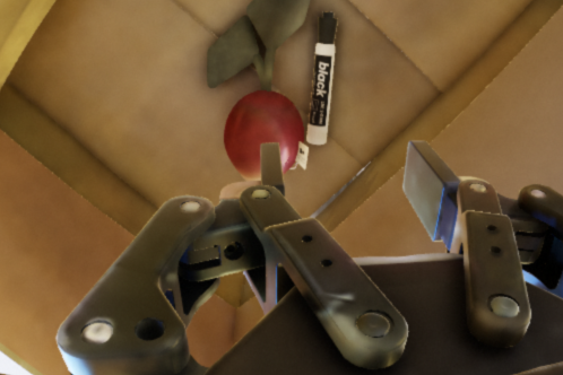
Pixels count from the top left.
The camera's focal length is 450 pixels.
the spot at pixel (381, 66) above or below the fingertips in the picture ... above
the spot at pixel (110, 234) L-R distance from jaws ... left by 6.2 inches
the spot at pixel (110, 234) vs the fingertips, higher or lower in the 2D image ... lower
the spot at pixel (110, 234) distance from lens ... 14.5 inches
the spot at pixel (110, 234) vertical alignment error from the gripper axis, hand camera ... down by 5.5 inches
